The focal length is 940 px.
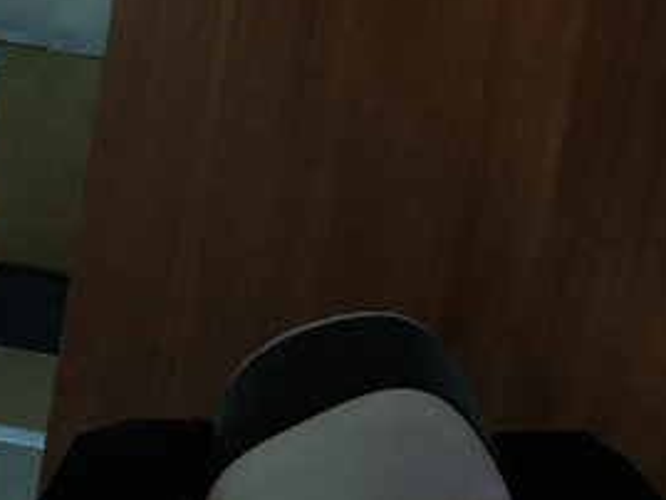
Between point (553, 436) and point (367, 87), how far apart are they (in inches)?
5.31

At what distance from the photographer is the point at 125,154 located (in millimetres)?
230

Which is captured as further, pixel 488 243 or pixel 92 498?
pixel 488 243

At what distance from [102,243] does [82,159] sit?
0.626 m

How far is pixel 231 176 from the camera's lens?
0.231m

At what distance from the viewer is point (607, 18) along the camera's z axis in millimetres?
226

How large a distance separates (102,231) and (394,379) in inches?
5.91

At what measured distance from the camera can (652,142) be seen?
23.0 cm

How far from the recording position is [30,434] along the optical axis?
2.871 feet

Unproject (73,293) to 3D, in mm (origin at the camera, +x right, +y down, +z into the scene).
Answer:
(-64, 11, 235)

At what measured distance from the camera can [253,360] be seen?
4.76 inches

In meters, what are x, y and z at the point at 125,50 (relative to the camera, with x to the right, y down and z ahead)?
(-0.051, -0.049, 0.227)

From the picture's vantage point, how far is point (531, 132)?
0.230 meters

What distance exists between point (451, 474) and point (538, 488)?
1.0 cm

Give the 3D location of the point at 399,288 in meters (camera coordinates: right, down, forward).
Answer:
(0.017, 0.009, 0.234)

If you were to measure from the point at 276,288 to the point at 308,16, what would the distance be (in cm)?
6.7

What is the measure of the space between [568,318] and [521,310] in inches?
0.46

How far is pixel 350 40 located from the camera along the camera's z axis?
0.745 ft

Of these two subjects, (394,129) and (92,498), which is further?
(394,129)

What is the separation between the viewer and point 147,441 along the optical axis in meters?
0.101
